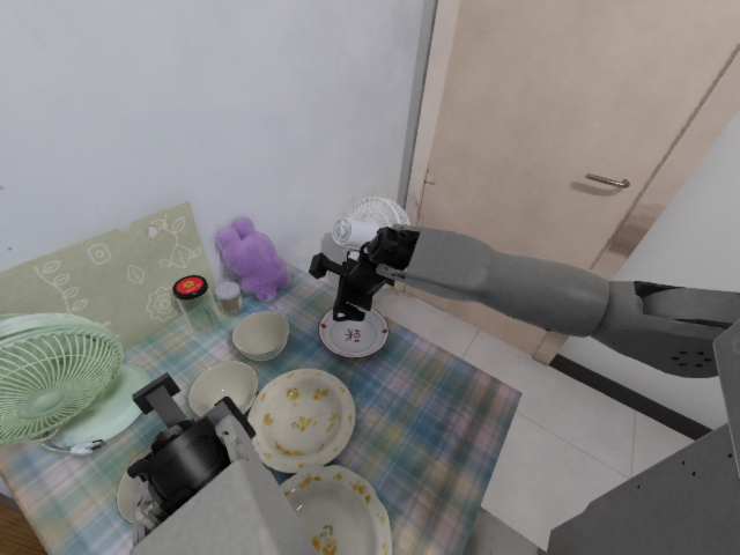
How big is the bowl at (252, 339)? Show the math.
True size ≈ 13.3 cm
Edge pixels: (242, 354), (281, 315)
Size in the image = √((281 - 242)² + (354 - 315)²) = 55 px
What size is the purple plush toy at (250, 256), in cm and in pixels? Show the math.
True size ≈ 21.8 cm
Edge pixels: (231, 226), (275, 293)
Size in the image = √((275 - 231)² + (293 - 226)²) = 80 px
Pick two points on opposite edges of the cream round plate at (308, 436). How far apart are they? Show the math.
True size ≈ 20.5 cm
Edge pixels: (288, 372), (315, 465)
Size in the image = √((315 - 288)² + (465 - 372)²) = 97 px
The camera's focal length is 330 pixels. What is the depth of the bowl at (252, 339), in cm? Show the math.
Distance from the camera = focal length × true size / size in the image = 330 × 13.3 / 55 = 79.8 cm
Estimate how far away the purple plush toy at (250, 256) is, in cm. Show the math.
Distance from the camera = focal length × true size / size in the image = 330 × 21.8 / 80 = 89.9 cm
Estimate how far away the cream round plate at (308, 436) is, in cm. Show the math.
Distance from the camera = focal length × true size / size in the image = 330 × 20.5 / 97 = 69.7 cm
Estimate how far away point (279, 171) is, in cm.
97.4
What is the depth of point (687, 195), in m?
1.080
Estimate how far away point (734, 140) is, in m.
0.957
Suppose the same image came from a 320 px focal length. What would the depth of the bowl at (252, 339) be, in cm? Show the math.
Distance from the camera = focal length × true size / size in the image = 320 × 13.3 / 55 = 77.4 cm
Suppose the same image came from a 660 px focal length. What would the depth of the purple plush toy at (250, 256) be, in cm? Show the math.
Distance from the camera = focal length × true size / size in the image = 660 × 21.8 / 80 = 179.8 cm
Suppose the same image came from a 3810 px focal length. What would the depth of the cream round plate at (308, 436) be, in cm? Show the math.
Distance from the camera = focal length × true size / size in the image = 3810 × 20.5 / 97 = 805.2 cm
